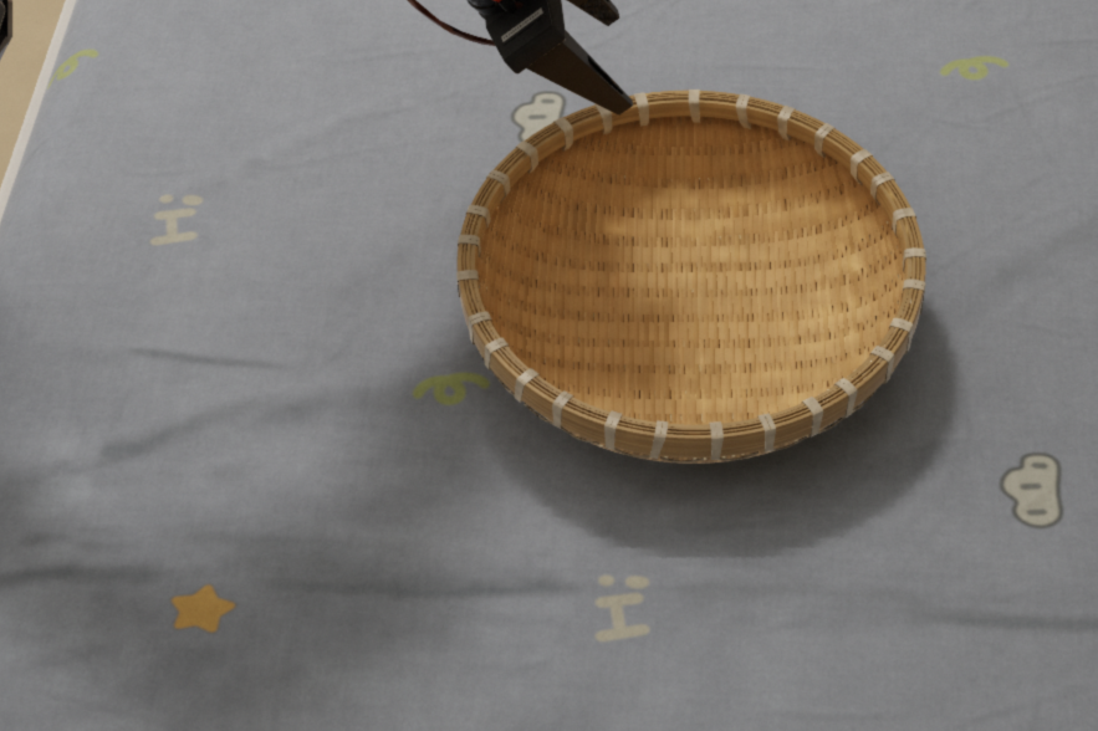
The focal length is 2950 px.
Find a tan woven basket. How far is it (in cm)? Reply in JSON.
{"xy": [604, 282], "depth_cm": 185.5}
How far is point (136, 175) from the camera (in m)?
1.97
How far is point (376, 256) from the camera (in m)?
1.90
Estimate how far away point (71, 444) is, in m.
1.79
